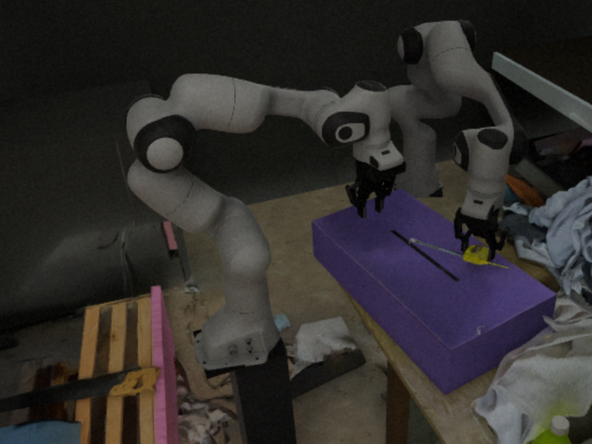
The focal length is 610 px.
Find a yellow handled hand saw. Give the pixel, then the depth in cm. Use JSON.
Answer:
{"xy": [113, 382], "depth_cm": 206.2}

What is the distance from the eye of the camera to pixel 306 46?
3.122 meters

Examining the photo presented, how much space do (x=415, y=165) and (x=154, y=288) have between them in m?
1.124

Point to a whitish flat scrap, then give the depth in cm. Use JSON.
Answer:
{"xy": [329, 338], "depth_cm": 257.8}

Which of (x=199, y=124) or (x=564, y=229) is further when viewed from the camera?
(x=564, y=229)

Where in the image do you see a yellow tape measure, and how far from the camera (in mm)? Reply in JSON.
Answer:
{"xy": [481, 255], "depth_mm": 1536}

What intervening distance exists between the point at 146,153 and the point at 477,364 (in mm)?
892

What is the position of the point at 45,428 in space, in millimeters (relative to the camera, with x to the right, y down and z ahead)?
(-743, 613, 1872)

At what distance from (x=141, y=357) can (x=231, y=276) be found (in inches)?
35.53

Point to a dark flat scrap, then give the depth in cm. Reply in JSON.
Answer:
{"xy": [337, 369], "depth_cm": 241.4}

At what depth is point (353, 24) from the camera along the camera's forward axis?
313.2cm

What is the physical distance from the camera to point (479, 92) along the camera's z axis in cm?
153.1

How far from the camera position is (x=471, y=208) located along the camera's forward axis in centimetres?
140.2

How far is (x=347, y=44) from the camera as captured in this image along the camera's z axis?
318.0 cm

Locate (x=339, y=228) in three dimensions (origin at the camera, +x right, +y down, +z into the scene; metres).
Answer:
(0.128, 0.018, 1.791)

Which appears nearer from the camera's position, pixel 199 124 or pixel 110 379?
pixel 199 124

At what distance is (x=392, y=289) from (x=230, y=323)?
41.4cm

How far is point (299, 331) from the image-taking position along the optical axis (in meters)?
2.635

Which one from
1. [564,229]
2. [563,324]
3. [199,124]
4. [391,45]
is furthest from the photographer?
[391,45]

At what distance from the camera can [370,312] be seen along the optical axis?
165.9cm

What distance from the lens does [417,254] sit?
165.1 cm
